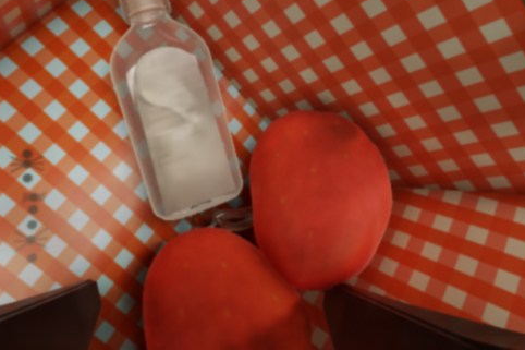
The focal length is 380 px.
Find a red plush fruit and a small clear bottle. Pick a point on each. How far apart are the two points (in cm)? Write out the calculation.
Red plush fruit: pixel (305, 171), depth ≈ 11.4 cm
Small clear bottle: pixel (169, 76), depth ≈ 12.3 cm
Offset in the image plane ≈ 5.2 cm
Depth offset = 12.3 - 11.4 = 0.9 cm
Distance = √(offset in the image plane² + depth offset²) = √(5.2² + 0.9²) = 5.3 cm
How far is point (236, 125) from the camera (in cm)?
15.4
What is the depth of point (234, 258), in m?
0.107
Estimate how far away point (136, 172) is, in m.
0.135
